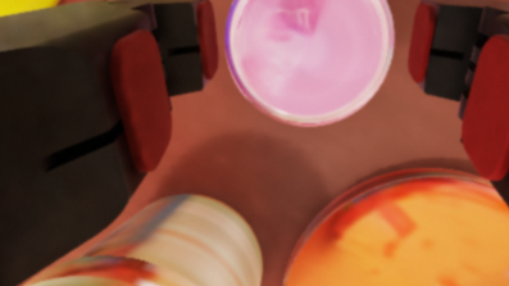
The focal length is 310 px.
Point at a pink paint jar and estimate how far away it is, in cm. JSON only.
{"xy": [310, 32], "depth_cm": 19.0}
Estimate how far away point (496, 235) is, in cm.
24.7
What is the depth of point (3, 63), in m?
0.048
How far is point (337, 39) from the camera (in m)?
0.190
